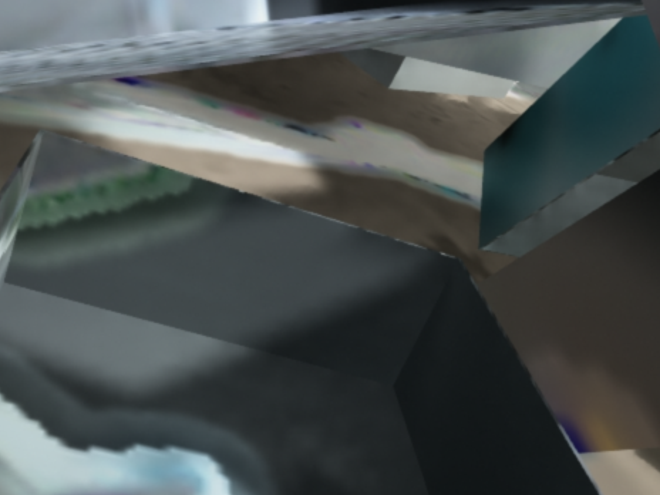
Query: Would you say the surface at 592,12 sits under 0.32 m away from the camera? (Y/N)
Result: Y.
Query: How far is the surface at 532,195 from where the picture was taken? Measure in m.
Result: ~0.306 m.
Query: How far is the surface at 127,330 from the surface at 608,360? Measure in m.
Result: ~0.128 m.
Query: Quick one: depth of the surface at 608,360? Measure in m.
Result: ~0.179 m.
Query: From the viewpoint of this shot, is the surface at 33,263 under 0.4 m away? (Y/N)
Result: Y.
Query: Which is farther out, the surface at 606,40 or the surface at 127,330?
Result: The surface at 606,40.
